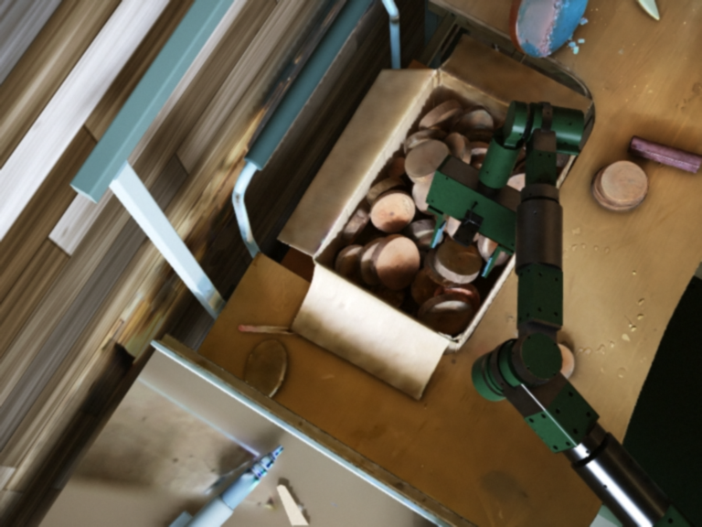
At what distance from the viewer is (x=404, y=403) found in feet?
5.68

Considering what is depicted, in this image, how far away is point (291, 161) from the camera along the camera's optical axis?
2.08m

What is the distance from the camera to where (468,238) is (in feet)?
5.28

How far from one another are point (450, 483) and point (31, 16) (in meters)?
0.97

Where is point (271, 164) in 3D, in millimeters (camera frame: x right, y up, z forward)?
(-142, 176, 1977)

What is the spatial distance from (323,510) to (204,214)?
20.43 inches

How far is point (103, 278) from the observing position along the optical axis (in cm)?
155.7

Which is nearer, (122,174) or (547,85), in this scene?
(122,174)

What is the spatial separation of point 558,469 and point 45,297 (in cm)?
80.3

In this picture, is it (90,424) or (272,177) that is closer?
(90,424)

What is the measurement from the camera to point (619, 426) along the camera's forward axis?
5.590 ft

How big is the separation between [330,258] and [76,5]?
785mm

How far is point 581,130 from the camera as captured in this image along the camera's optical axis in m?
1.47

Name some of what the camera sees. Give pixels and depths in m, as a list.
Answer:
- purple cylinder [692,162]: 1.772 m
- wooden disc [459,258]: 1.714 m

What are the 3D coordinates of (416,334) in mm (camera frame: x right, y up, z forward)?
(99, -108, 1692)

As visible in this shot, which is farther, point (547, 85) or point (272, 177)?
point (272, 177)

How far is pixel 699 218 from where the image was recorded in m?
1.78

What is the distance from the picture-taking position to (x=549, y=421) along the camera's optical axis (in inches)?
54.05
